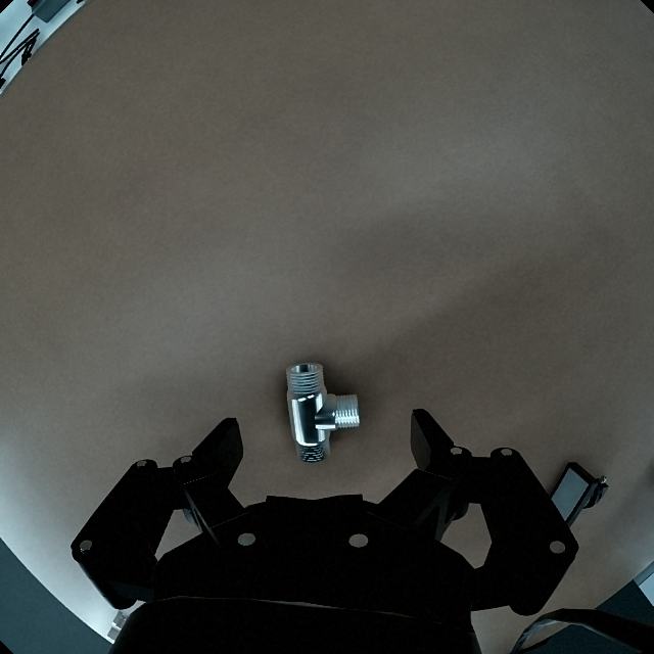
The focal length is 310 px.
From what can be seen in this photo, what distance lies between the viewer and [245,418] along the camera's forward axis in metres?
0.192

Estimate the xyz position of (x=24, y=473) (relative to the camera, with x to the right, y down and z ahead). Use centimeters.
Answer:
(-38.2, 18.5, 22.8)

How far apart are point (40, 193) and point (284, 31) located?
23.2 cm

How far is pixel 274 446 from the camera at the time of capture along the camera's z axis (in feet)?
0.639

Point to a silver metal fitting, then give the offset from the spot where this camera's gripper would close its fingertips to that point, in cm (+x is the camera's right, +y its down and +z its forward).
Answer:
[314,410], offset (-0.6, -0.7, 0.1)

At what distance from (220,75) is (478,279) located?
21.3cm

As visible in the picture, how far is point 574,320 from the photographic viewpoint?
0.171 meters

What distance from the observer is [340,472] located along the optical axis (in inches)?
7.75

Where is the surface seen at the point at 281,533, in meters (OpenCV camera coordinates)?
(-0.012, 0.057, 0.072)

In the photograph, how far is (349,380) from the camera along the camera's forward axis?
18.4 cm

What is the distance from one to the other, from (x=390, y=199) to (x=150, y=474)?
17.8 centimetres

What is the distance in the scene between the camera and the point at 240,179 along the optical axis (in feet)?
0.540

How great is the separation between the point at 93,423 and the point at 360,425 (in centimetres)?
21.7

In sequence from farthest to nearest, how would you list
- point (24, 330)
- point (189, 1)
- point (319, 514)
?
1. point (24, 330)
2. point (189, 1)
3. point (319, 514)

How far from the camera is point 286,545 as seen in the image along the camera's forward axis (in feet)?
0.222

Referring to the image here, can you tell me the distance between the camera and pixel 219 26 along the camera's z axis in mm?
141

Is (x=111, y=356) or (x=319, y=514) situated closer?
(x=319, y=514)

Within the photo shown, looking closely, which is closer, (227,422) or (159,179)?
(227,422)
